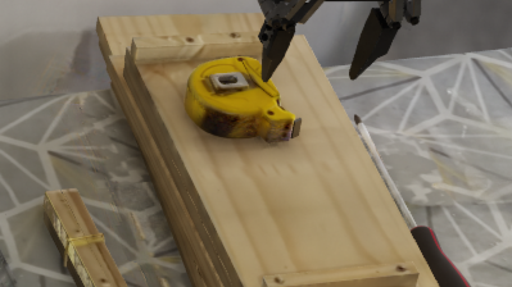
What gripper opening do I need for the yellow tape measure seen at (209, 99)? (in m) Return JSON. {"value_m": 0.07}
Judging from the image, how far is the yellow tape measure seen at (209, 99) from the board seen at (185, 196)? (in m) Return JSON. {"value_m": 0.07}
Distance of the board seen at (185, 196) from the lens? (in m) Return JSON. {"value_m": 2.31}
Looking at this photo, what's the depth of the yellow tape measure seen at (209, 99)? (in m) Return JSON. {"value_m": 2.33}
